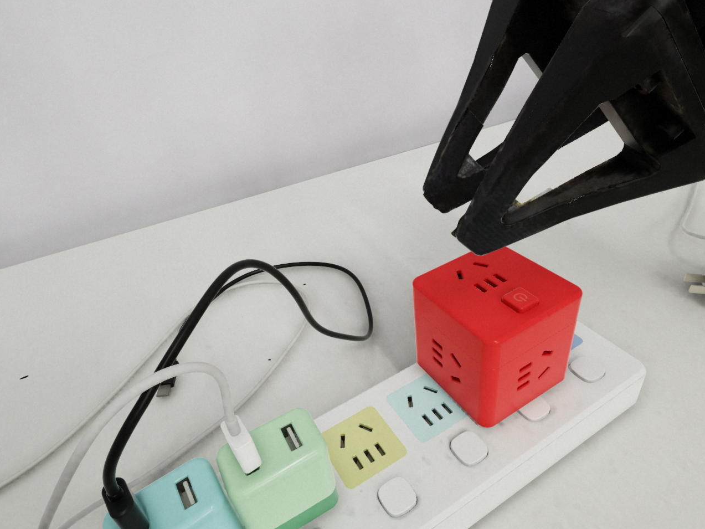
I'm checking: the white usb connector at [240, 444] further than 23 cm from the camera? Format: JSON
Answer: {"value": false}
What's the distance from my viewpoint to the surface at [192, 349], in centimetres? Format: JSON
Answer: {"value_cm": 33.5}
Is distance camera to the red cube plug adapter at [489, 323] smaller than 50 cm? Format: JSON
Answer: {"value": true}
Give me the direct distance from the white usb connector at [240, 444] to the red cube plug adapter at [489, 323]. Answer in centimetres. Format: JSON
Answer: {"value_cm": 11.4}
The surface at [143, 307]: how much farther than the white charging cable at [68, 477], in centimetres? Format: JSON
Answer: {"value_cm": 25.5}
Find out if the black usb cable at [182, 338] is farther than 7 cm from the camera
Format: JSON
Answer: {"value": true}
